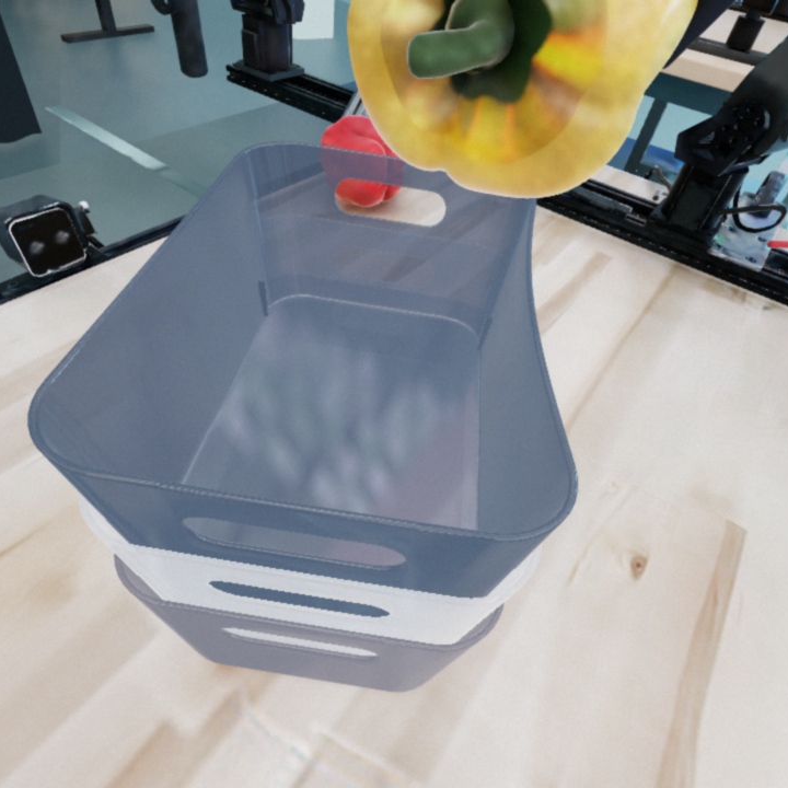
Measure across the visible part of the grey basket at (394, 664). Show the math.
Physical size: about 10.6 cm
Edges: (148, 609), (468, 649)
Size in pixels = sqrt((468 - 148)^2 + (649 - 609)^2) = 322 px
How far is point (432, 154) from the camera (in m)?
0.126
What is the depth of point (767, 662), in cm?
26.2
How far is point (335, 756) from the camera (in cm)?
21.5
